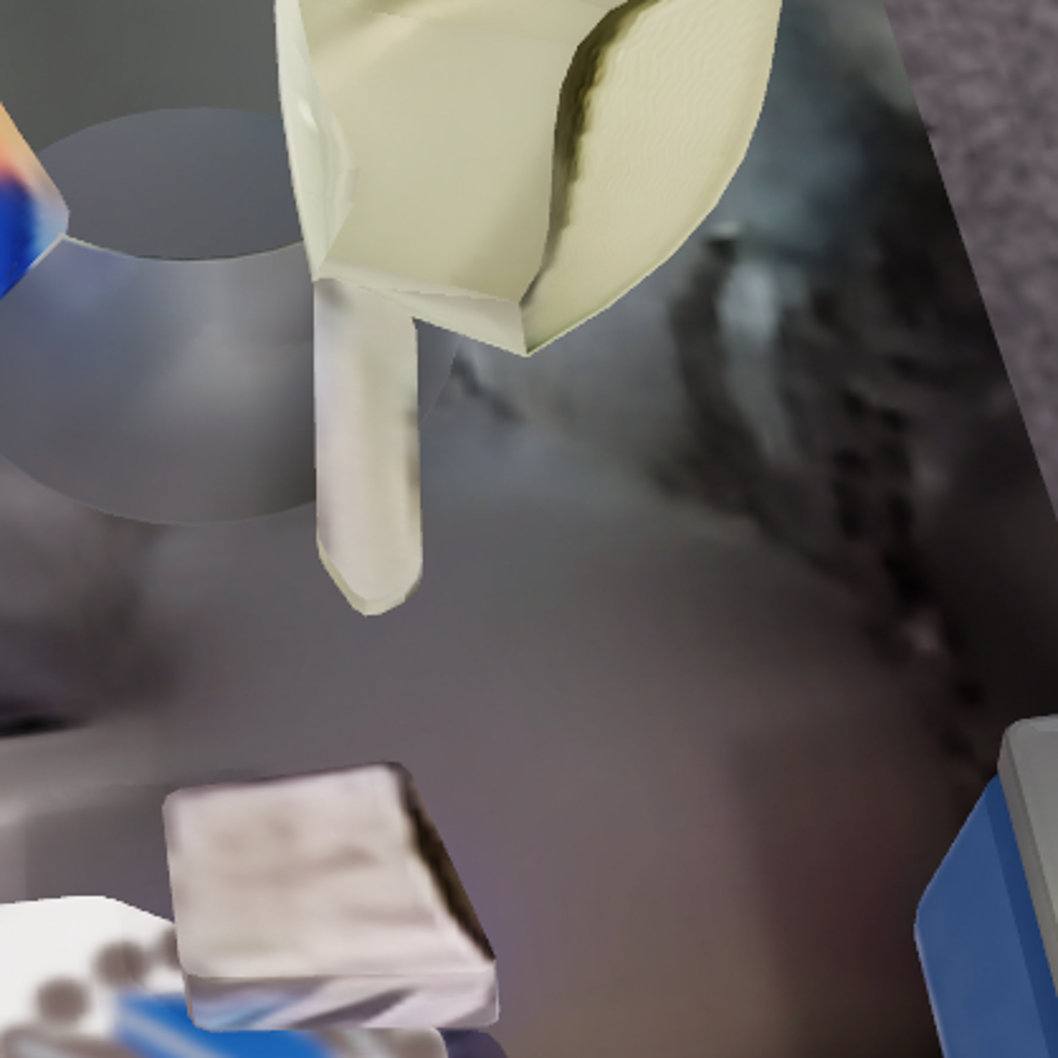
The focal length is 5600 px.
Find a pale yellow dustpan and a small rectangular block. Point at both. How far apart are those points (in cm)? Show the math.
Pale yellow dustpan: at (411, 153), depth ≈ 182.2 cm
Small rectangular block: at (307, 887), depth ≈ 175.5 cm
Gap across the image ≈ 23.9 cm
Depth gap = 182.2 - 175.5 = 6.7 cm
Total distance = √(gap across the image² + depth gap²) = √(23.9² + 6.7²) = 24.8 cm
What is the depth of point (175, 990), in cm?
177.2
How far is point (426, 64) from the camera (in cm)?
183.6
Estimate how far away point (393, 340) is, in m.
1.680
